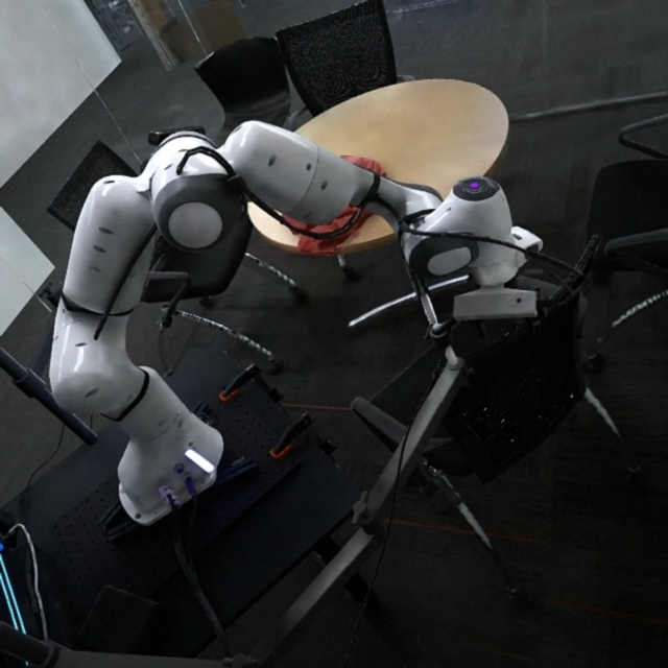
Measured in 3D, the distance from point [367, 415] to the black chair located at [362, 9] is 1.84 m.
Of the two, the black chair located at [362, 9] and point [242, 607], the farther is the black chair located at [362, 9].
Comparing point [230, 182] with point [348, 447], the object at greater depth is point [348, 447].
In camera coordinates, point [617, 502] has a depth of 1.91 m.
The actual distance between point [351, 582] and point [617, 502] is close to 0.80 m.
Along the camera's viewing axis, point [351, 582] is 1.76 m out.
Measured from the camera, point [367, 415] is 1.64 m away.
